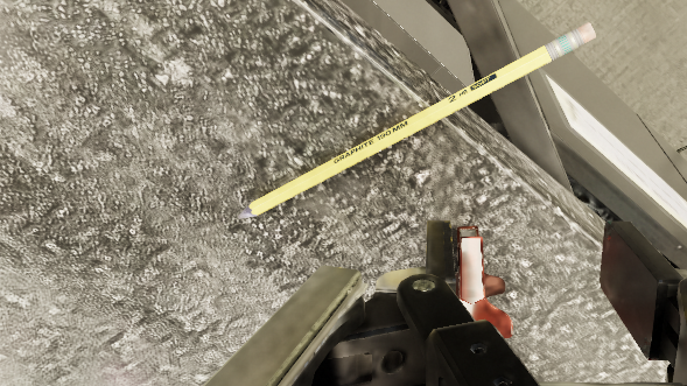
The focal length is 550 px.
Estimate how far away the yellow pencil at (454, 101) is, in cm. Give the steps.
True size ≈ 18.3 cm
Endpoints: (238, 215), (593, 29)
Size in pixels = √((593 - 238)² + (215 - 29)²) = 401 px
Distance = focal length × true size / size in pixels = 550 × 18.3 / 401 = 25.1 cm
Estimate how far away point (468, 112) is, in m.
0.277
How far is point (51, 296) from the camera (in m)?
0.313
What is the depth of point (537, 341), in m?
0.321
